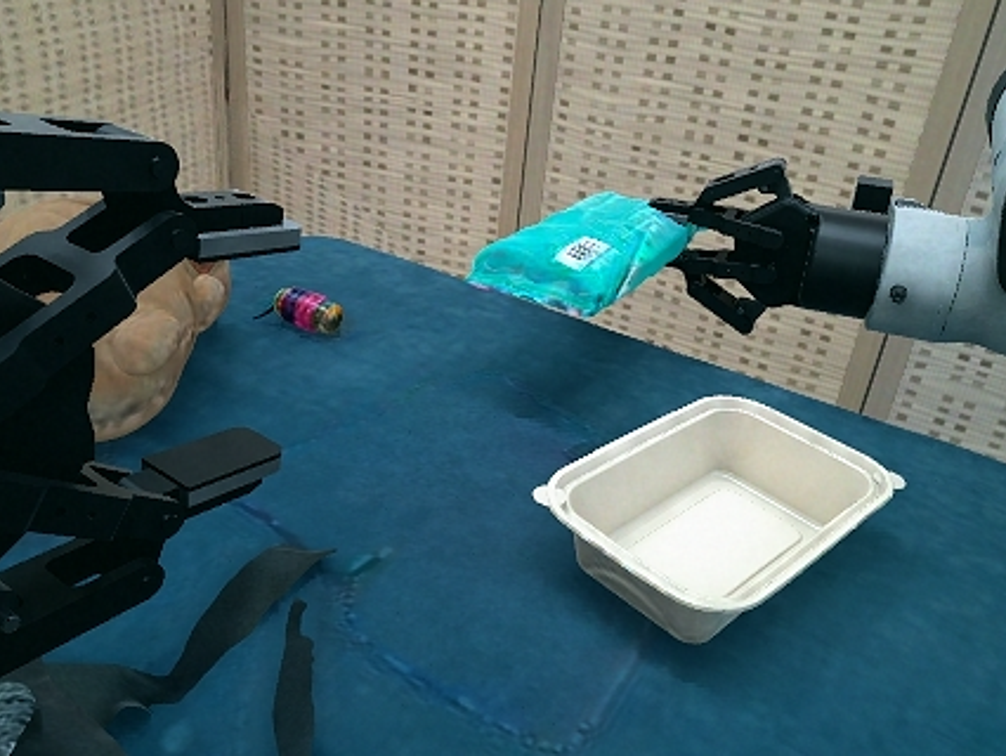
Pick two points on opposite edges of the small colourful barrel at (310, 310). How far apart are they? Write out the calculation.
Real size ~ 5.3 cm
Endpoints: (274, 302), (342, 318)
Size in pixels = sqrt((342 - 274)**2 + (318 - 302)**2) = 70 px
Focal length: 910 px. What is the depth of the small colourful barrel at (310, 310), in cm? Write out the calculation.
Distance = focal length * real size / size in pixels = 910 * 5.3 / 70 = 68.9 cm
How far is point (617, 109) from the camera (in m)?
1.093
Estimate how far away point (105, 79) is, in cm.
101.2
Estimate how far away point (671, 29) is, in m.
1.027
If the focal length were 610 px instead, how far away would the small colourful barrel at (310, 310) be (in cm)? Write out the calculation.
Distance = focal length * real size / size in pixels = 610 * 5.3 / 70 = 46.2 cm
